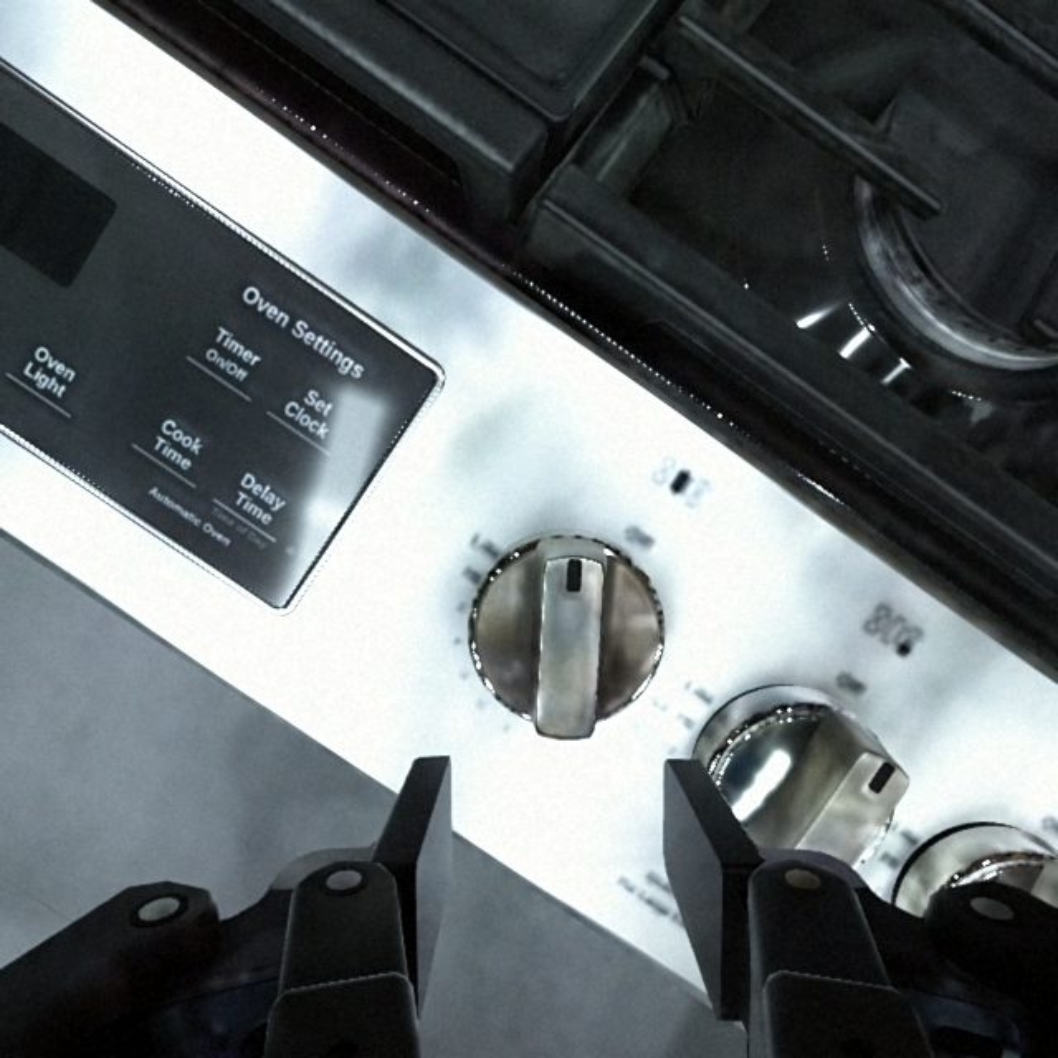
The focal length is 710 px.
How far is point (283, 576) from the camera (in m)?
0.191
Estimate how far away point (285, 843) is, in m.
1.009
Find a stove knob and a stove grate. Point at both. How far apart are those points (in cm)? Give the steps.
Stove knob: pixel (539, 627), depth ≈ 15.5 cm
Stove grate: pixel (604, 166), depth ≈ 18.6 cm
Difference in the image plane ≈ 11.8 cm
Depth difference = 18.6 - 15.5 = 3.1 cm
Distance = sqrt(difference in the image plane^2 + depth difference^2) = sqrt(11.8^2 + 3.1^2) = 12.2 cm
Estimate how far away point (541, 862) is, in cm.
19.9
